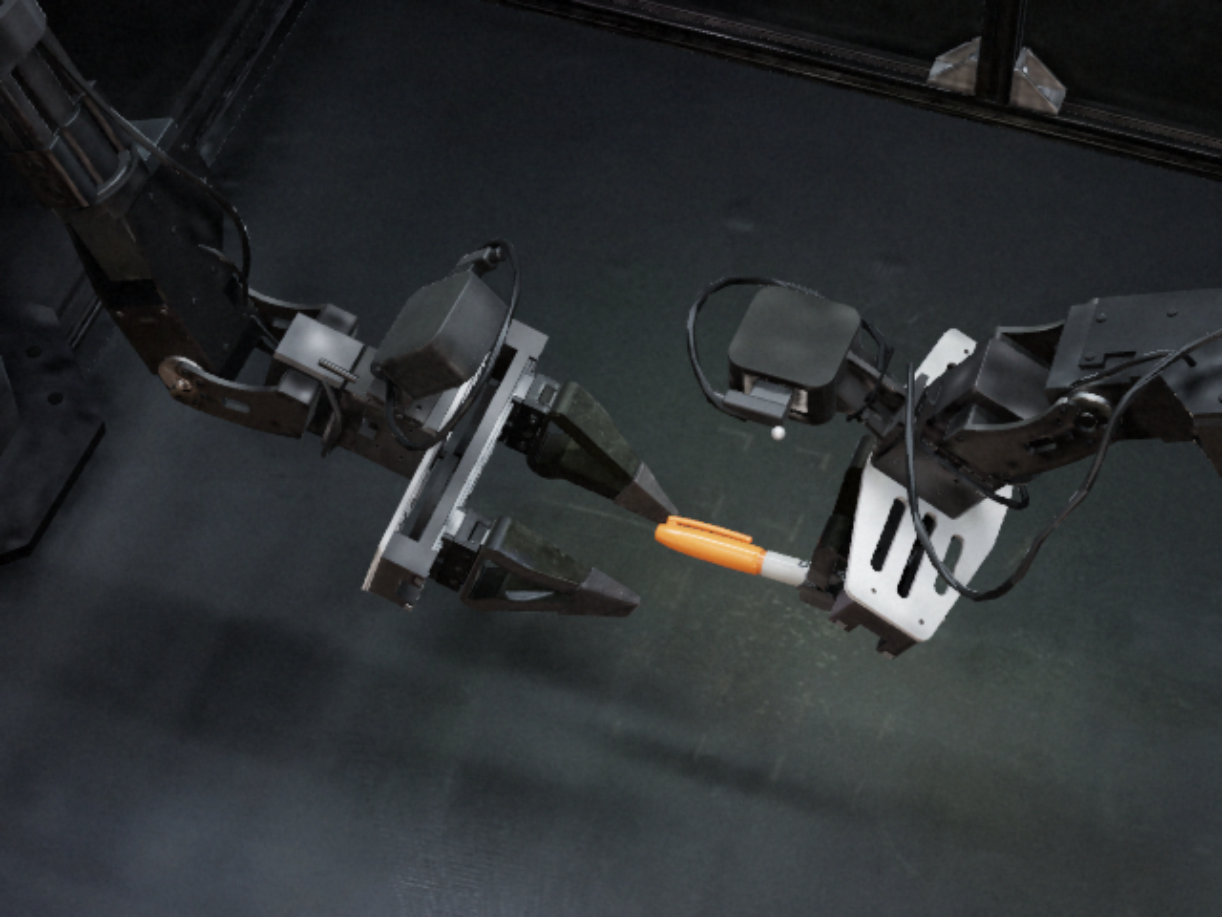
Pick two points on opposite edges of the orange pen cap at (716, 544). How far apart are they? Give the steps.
Physical size ≈ 4.9 cm
Opposite edges: (658, 527), (757, 557)
Apparent size = sqrt((757 - 658)^2 + (557 - 527)^2) = 103 px
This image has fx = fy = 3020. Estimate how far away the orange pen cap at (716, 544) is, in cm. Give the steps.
Distance = focal length * physical size / apparent size = 3020 * 4.9 / 103 = 143.7 cm
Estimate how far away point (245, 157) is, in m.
1.702
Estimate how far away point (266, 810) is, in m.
1.434
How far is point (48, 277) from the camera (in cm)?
165.0
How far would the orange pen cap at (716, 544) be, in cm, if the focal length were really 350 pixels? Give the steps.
Distance = focal length * physical size / apparent size = 350 * 4.9 / 103 = 16.7 cm
